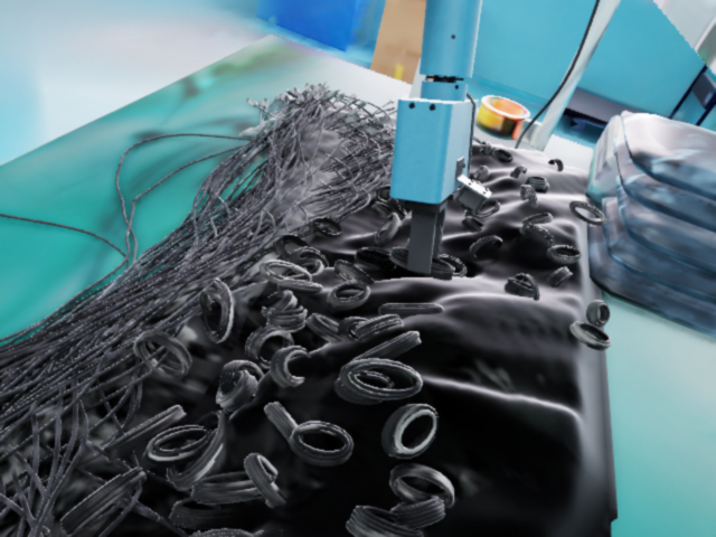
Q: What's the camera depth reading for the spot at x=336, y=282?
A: ~571 millimeters
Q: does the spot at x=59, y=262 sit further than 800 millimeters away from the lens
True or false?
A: false
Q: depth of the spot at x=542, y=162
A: ~1067 millimeters
